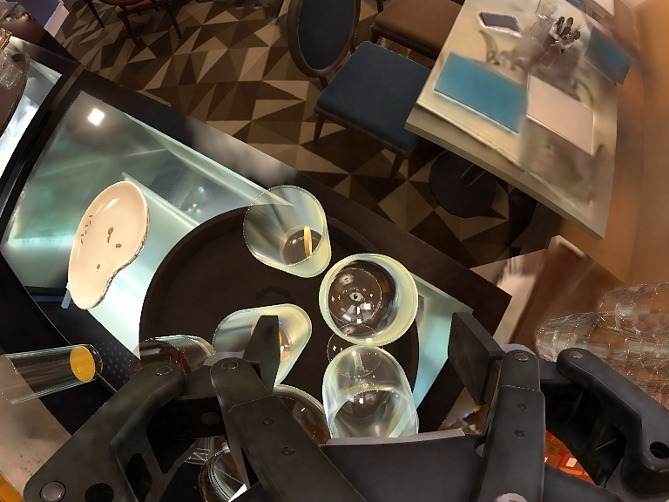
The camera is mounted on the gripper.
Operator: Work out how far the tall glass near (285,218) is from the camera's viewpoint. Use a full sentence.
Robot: The tall glass near (285,218) lies at roughly 307 millimetres from the camera.
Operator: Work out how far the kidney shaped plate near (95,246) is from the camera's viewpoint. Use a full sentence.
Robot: The kidney shaped plate near (95,246) lies at roughly 387 millimetres from the camera.
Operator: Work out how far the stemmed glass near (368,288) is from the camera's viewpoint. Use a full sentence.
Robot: The stemmed glass near (368,288) lies at roughly 270 millimetres from the camera.
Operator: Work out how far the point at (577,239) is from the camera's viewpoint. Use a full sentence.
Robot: The point at (577,239) lies at roughly 1134 millimetres from the camera.
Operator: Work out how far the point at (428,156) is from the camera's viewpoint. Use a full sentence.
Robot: The point at (428,156) lies at roughly 1679 millimetres from the camera.
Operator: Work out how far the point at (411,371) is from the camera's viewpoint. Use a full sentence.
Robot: The point at (411,371) lies at roughly 352 millimetres from the camera.
